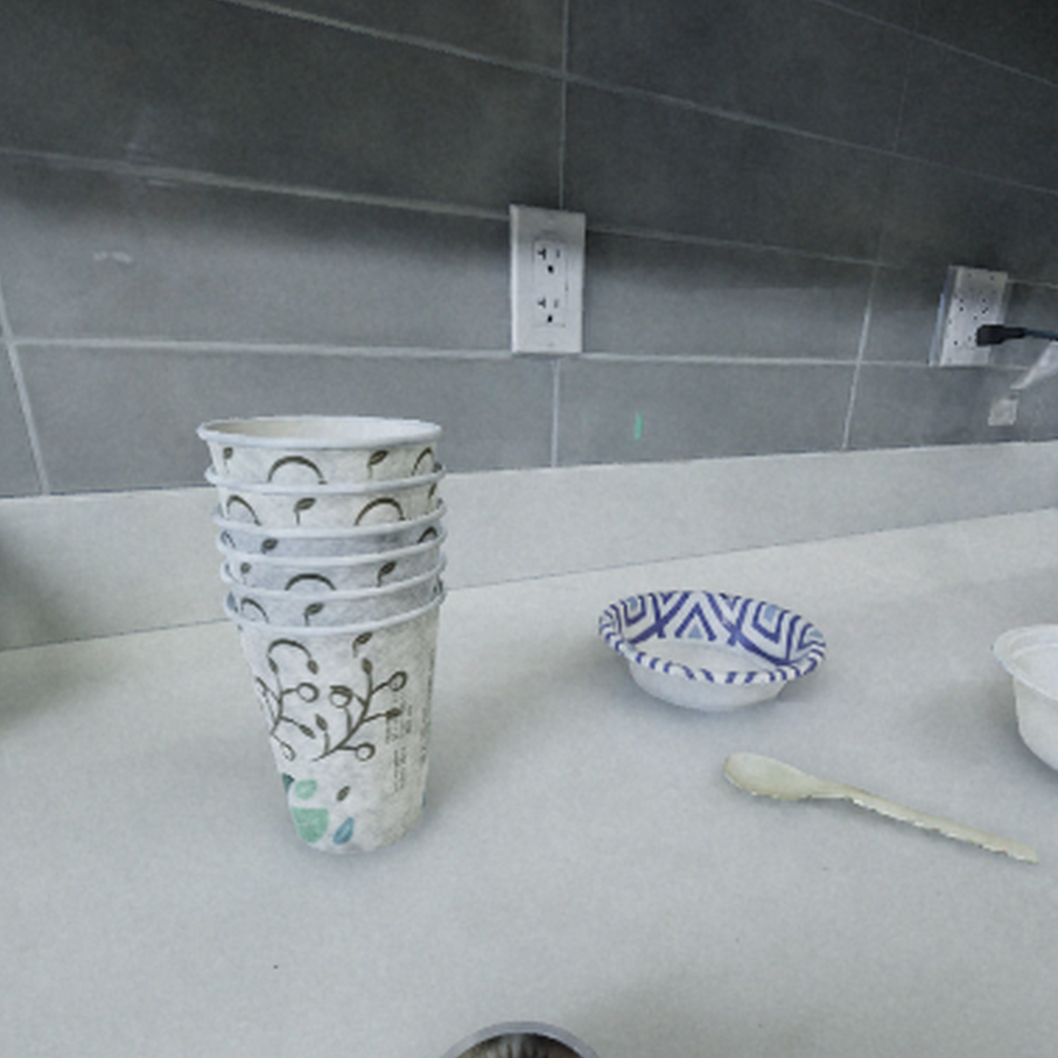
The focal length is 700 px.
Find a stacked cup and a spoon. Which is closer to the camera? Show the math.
Stacked cup: at (278, 452), depth: about 23.4 cm
Spoon: at (757, 779), depth: about 37.0 cm
Depths: 23.4 < 37.0
Closer to the camera: stacked cup
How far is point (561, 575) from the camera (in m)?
0.69
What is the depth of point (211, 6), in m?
0.44
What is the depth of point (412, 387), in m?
0.58
